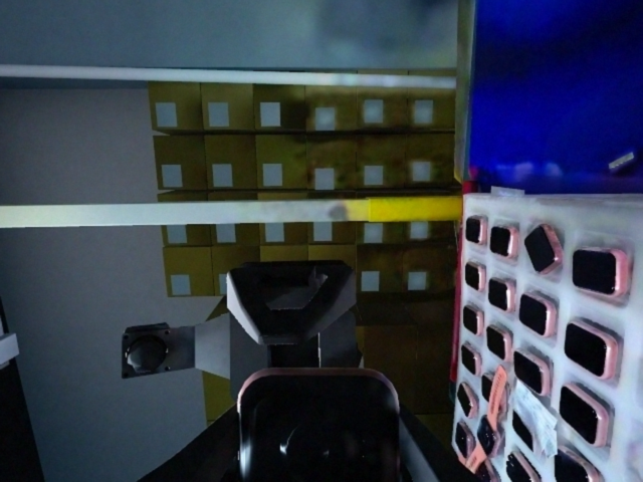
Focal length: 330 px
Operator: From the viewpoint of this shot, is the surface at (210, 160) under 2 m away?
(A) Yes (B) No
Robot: (A)
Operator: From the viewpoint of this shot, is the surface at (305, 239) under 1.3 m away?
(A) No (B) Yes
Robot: (A)
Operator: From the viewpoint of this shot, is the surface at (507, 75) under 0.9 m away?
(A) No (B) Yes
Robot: (B)
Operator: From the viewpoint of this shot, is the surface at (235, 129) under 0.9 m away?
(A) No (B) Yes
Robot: (A)
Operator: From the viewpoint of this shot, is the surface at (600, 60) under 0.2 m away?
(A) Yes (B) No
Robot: (B)
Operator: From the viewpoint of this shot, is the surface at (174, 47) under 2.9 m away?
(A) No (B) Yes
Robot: (B)
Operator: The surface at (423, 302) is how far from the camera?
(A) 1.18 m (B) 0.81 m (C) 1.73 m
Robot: (C)
